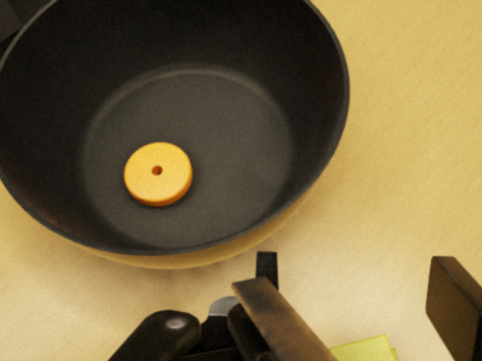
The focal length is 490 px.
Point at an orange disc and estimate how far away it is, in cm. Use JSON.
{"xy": [167, 190], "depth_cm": 26.7}
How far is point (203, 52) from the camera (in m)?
0.31
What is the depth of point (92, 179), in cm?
28.4
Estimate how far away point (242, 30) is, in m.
0.29
